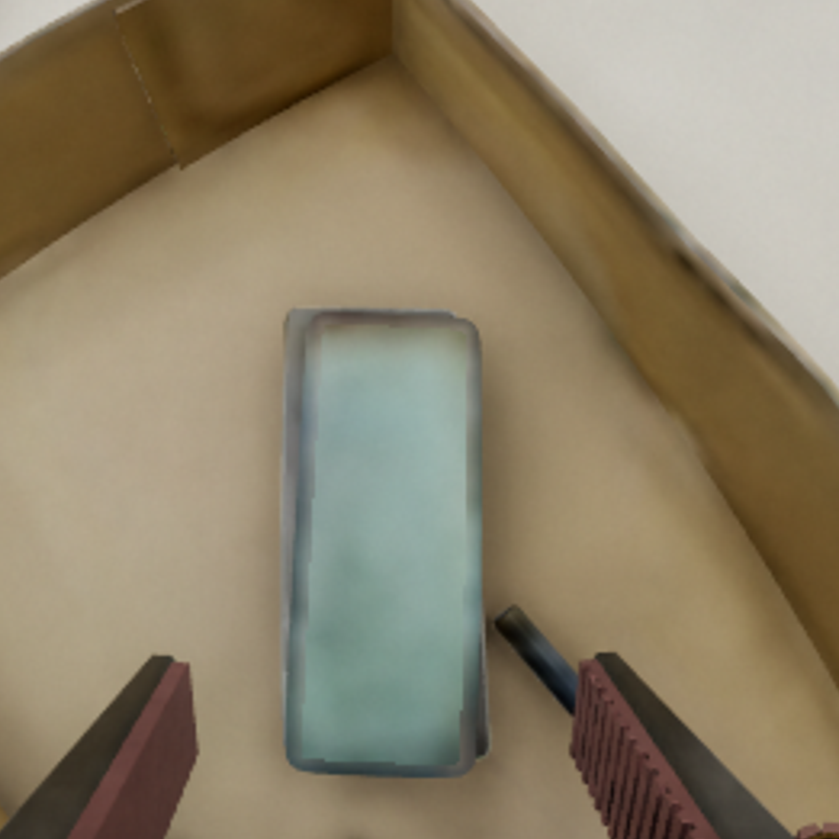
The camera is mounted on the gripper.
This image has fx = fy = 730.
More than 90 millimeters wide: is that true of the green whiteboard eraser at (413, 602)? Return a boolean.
False
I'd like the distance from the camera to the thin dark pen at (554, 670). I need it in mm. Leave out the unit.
165
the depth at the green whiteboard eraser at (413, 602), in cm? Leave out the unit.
14.7
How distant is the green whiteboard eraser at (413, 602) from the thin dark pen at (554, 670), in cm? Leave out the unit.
4.8
